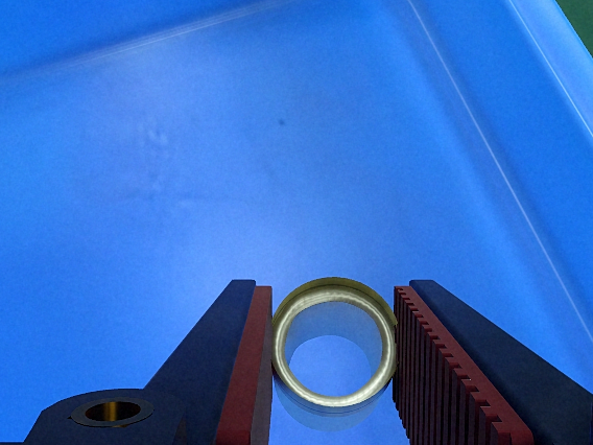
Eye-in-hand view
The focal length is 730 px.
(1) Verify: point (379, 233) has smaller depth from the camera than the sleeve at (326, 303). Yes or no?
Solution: No.
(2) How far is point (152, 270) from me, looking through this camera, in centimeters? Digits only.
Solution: 20.7
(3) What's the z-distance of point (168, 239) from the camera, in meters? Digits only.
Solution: 0.211
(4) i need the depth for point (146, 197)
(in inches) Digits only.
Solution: 8.5
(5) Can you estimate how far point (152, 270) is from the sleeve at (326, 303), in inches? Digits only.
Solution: 3.4
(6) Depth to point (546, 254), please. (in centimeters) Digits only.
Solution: 20.7
